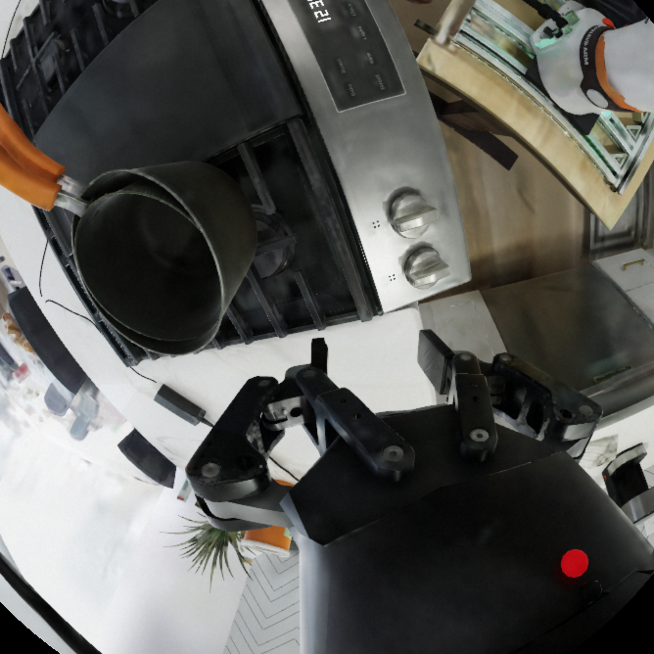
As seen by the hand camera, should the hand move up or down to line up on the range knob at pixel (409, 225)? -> up
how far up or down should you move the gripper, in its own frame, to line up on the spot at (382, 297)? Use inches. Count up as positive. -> -1
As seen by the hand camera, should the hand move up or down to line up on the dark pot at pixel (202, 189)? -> up
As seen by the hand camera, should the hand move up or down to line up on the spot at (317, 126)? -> up
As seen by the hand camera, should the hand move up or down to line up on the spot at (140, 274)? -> up
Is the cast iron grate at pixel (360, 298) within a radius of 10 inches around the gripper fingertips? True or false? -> true
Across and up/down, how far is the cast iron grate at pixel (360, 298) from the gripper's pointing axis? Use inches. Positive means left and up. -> -1, -1
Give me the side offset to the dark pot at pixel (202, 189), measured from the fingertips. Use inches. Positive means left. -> +5
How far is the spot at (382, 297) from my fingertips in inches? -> 9
